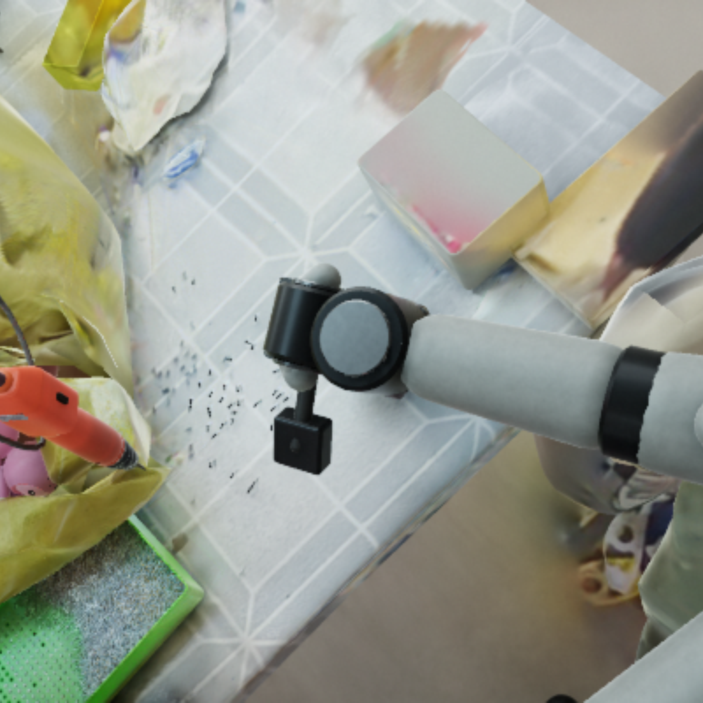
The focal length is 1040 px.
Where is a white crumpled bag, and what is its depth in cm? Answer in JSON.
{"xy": [143, 64], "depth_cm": 110.1}
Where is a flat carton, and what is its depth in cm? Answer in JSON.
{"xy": [682, 178], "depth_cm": 88.1}
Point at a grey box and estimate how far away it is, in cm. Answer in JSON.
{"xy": [468, 173], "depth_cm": 89.3}
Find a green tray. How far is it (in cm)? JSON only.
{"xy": [9, 674], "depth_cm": 94.6}
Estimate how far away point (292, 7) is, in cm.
112.2
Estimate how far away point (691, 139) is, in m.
0.890
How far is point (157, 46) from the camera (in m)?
1.101
